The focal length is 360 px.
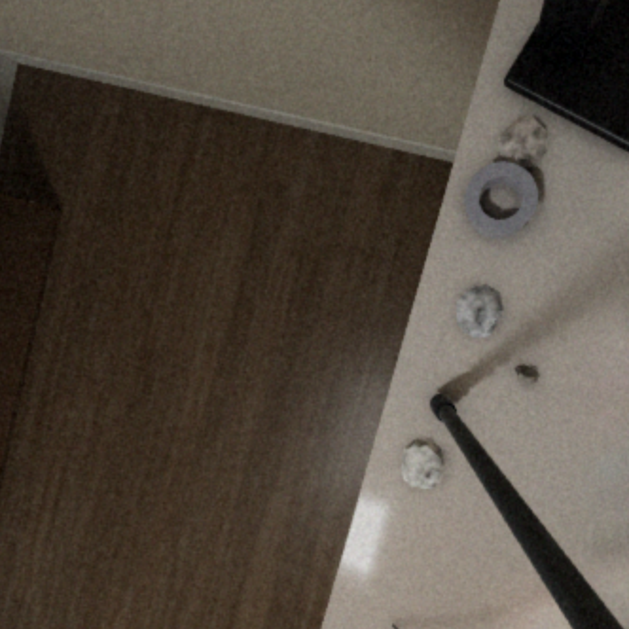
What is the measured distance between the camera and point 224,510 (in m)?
1.294

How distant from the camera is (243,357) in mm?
1267

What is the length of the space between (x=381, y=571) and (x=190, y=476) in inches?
45.08

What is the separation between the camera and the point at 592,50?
0.242 metres

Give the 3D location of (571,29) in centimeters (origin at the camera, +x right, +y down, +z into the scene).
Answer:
(19.3, -21.5, 22.8)

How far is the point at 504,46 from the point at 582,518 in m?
0.418

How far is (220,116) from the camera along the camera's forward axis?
4.284 ft

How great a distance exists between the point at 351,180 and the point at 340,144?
4.58 inches

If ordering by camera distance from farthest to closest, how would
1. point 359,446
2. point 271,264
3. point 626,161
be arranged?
point 271,264 > point 359,446 > point 626,161

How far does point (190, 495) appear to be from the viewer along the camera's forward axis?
4.427 feet

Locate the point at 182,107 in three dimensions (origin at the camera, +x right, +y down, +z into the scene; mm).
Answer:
(-366, -670, 1366)

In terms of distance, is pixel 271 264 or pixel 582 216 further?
pixel 271 264

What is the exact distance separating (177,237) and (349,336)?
668 mm

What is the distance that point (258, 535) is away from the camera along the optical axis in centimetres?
124.1

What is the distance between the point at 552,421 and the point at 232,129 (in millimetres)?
1299

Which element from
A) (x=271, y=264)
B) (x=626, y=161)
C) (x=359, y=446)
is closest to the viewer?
(x=626, y=161)

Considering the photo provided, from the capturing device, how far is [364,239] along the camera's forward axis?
109.2 centimetres

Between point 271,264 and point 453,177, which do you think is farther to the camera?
point 271,264

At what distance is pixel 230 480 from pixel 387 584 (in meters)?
1.046

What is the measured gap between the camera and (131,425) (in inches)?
57.02

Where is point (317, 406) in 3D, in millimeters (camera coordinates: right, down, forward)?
(44, 288, 1155)

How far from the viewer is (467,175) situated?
29.7cm

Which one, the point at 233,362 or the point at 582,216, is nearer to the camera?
the point at 582,216
